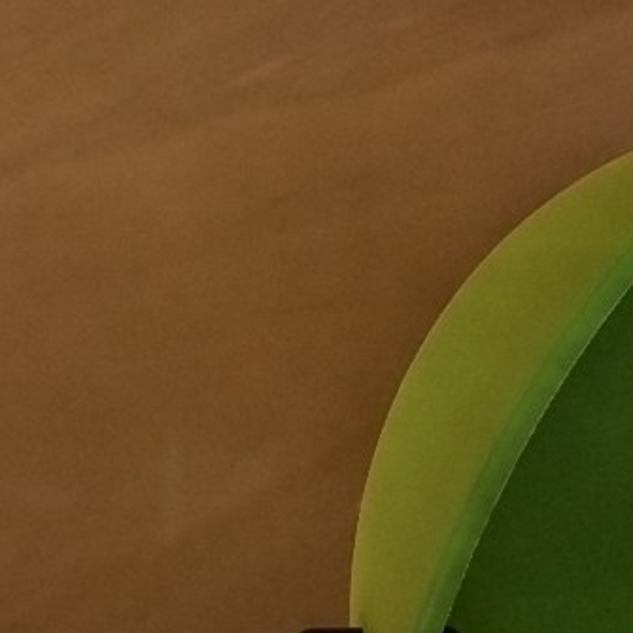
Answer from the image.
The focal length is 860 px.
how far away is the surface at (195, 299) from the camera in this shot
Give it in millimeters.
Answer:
138 mm.
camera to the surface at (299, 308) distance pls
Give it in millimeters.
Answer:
142 mm.
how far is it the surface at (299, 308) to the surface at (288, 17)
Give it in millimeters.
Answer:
47 mm.
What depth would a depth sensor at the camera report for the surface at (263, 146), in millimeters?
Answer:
136 mm.
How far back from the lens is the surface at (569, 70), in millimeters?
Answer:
144 mm.
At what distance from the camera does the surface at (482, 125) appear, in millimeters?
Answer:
142 mm.
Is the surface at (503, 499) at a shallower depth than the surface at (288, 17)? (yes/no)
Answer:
Yes.
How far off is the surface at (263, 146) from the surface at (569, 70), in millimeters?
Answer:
56 mm.
